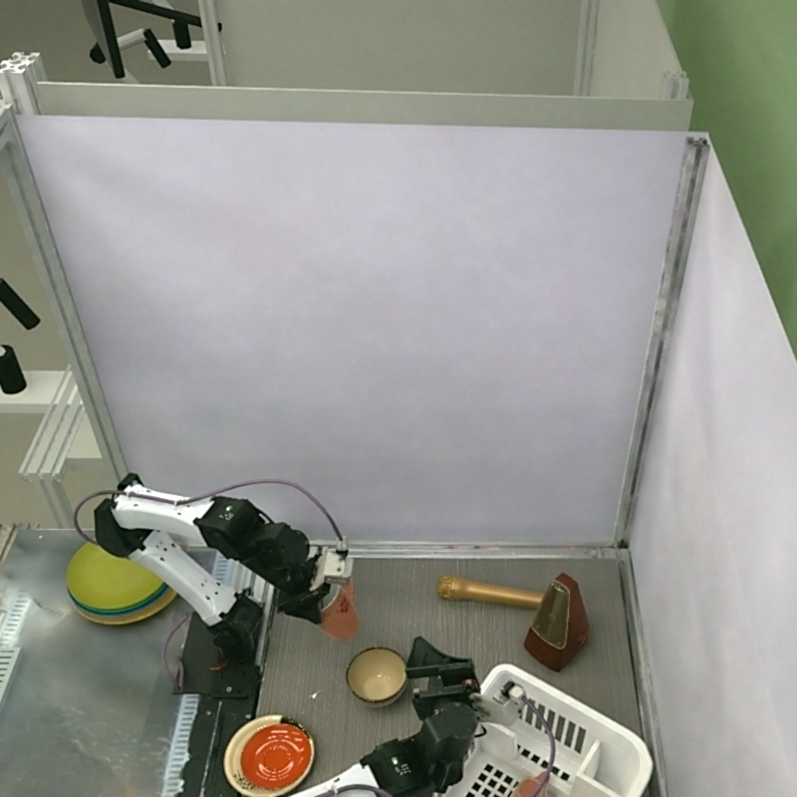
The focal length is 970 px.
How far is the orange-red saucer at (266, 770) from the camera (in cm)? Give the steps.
Physical size ≈ 12.0 cm
Edge pixels: (249, 782), (301, 730)
Size in pixels = √((301 − 249)² + (782 − 730)²) = 74 px
Distance = focal length × physical size ÷ size in pixels = 970 × 12.0 ÷ 74 = 157.3 cm
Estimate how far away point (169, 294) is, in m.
1.672
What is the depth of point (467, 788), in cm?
166.4
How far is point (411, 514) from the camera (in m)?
2.080
